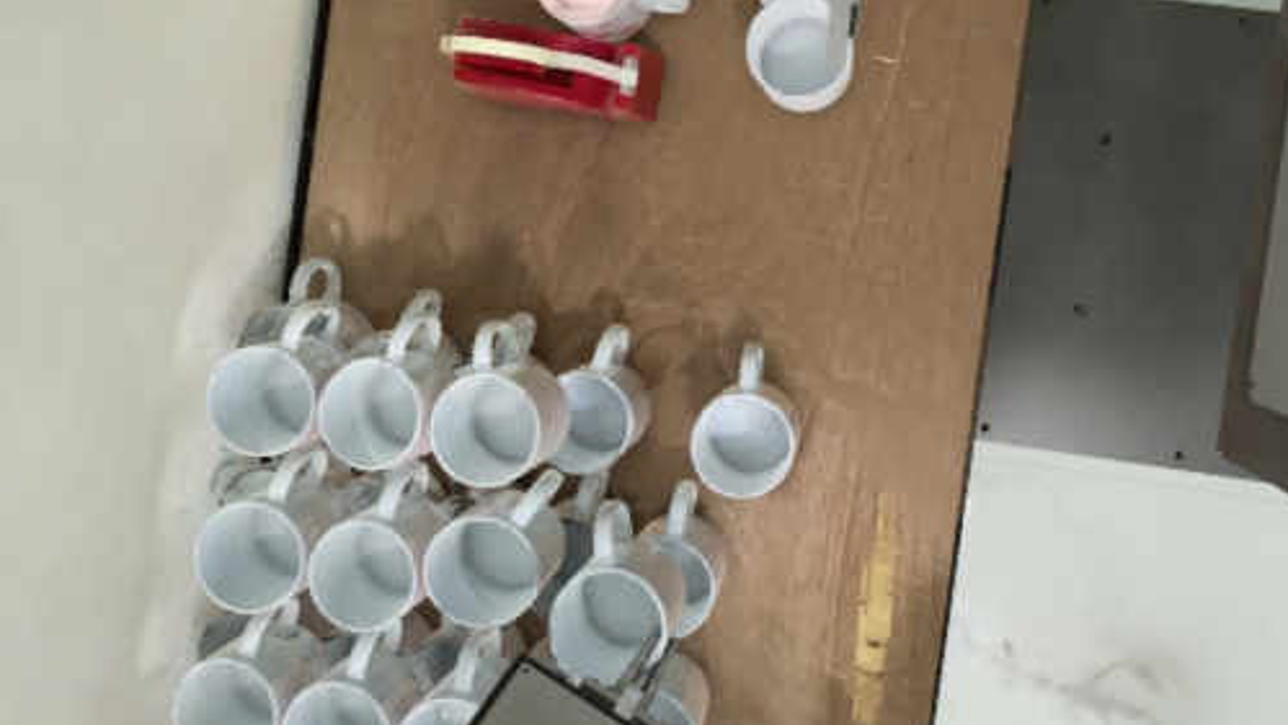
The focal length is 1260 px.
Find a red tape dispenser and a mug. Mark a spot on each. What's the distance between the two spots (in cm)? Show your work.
Red tape dispenser: at (540, 73), depth ~ 104.6 cm
Mug: at (231, 558), depth ~ 98.3 cm
Difference in the image plane ~ 45.1 cm
Depth difference = 104.6 - 98.3 = 6.3 cm
Distance = sqrt(difference in the image plane**2 + depth difference**2) = sqrt(45.1**2 + 6.3**2) = 45.5 cm
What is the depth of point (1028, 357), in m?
1.382
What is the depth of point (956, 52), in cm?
106.6
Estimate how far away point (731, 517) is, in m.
1.093
